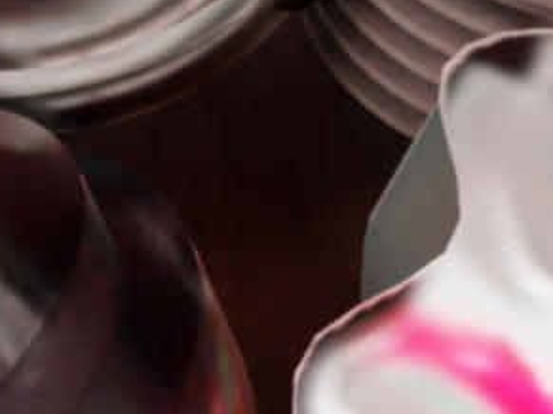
Does the spot at pixel (137,181) or the spot at pixel (63,375) sit farther from the camera?
The spot at pixel (137,181).
quick check: the spot at pixel (451,223) or the spot at pixel (500,293) closer to cam?
The spot at pixel (500,293).
If you stretched a string from the spot at pixel (443,95) straight to the spot at pixel (63,375), how long would it be in millimeters?
~76 mm.
Nearer to camera: the spot at pixel (151,318), or the spot at pixel (552,190)?
The spot at pixel (552,190).
Is the spot at pixel (443,95) nearer than 400 mm to the camera or not?
Yes.
Could you tell me how far apart the spot at pixel (500,293) and the spot at pixel (552,190) really are in millimeters?
~17 mm.
Between the spot at pixel (451,223) and the spot at pixel (151,318), what's the distance in millimeters?
~60 mm.
